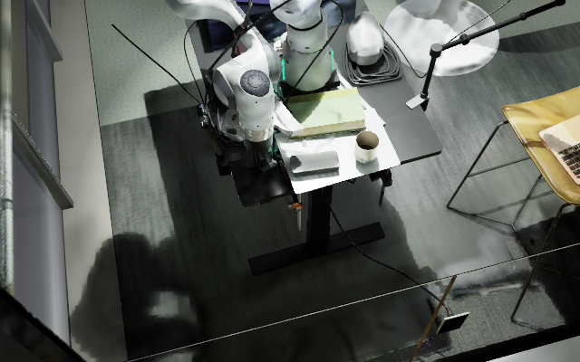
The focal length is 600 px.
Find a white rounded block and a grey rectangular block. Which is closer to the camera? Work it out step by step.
White rounded block: at (360, 39), depth ≈ 180.7 cm
Grey rectangular block: at (318, 166), depth ≈ 158.3 cm
Comparison: 158.3 < 180.7
Closer: grey rectangular block
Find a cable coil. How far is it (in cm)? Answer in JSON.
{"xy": [389, 48], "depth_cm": 190.6}
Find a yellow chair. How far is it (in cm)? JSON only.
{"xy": [552, 114], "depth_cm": 199.6}
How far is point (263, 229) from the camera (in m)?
2.63
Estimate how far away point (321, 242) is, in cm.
238.6
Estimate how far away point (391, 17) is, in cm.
328.5
